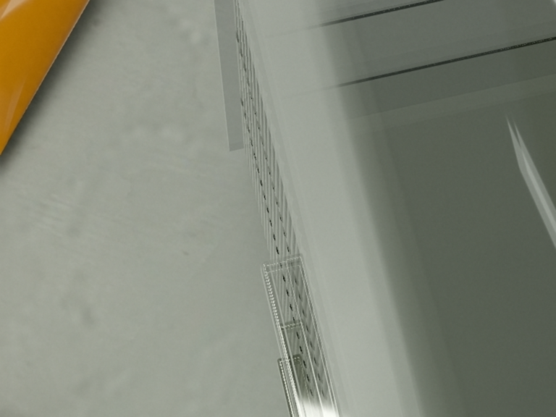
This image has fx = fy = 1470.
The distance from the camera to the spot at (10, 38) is 50 centimeters.
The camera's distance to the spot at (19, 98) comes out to 50 centimeters.
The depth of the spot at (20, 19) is 50 centimeters.
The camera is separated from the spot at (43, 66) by 50 centimeters.
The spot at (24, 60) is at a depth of 50 centimeters.
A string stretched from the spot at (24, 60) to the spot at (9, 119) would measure 2 centimeters.
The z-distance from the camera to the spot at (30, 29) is 50 centimeters.
